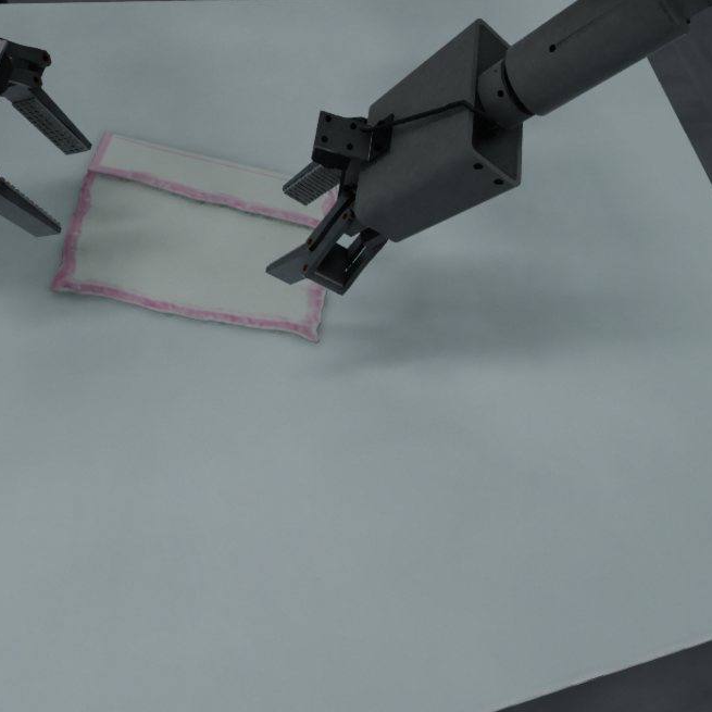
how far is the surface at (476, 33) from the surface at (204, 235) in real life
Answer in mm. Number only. 317
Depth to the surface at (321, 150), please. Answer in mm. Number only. 412
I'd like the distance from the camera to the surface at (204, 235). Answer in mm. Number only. 610
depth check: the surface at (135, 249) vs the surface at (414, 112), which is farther surface at (135, 249)
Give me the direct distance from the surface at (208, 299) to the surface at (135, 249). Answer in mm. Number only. 78
